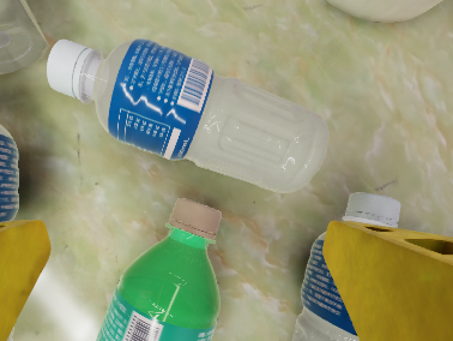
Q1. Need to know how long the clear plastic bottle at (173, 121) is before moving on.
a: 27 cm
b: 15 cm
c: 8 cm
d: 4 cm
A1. b: 15 cm

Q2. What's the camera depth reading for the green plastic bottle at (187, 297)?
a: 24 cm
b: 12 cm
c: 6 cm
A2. b: 12 cm

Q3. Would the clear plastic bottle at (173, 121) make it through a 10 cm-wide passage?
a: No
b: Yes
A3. b: Yes

